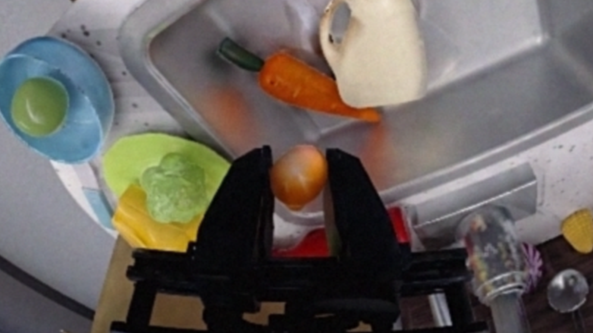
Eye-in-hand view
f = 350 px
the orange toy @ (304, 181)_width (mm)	20
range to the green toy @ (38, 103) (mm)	142
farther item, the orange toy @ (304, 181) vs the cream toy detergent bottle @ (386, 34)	cream toy detergent bottle
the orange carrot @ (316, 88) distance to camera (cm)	22.4
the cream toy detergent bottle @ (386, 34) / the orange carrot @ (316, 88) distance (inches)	2.3
